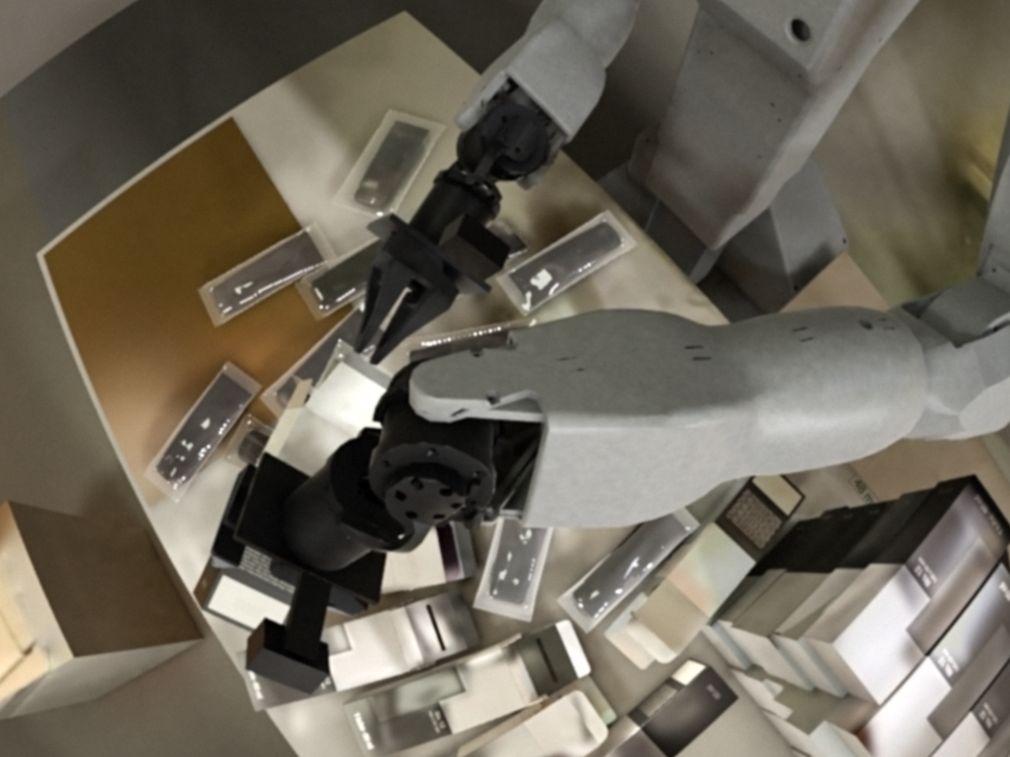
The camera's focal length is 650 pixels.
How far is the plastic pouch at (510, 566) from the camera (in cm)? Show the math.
Physical size ≈ 5.5 cm
Endpoints: (487, 561), (540, 574)
Size in pixels = √((540 − 487)² + (574 − 561)²) = 55 px
Depth = focal length × physical size ÷ size in pixels = 650 × 5.5 ÷ 55 = 65.0 cm
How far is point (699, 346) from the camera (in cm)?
33.9
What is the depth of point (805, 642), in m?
0.39
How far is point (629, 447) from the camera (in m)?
0.30
